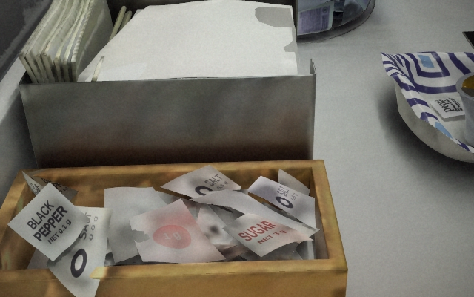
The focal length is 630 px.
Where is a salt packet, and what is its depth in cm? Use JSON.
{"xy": [205, 180], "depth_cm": 35.1}
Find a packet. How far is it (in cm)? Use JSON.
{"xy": [184, 244], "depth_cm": 31.4}
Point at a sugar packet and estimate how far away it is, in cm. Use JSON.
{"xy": [256, 235], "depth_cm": 31.6}
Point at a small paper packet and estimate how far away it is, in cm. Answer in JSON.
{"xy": [453, 105], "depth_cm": 51.5}
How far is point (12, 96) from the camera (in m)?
0.366
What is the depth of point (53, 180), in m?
0.360
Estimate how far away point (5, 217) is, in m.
0.328
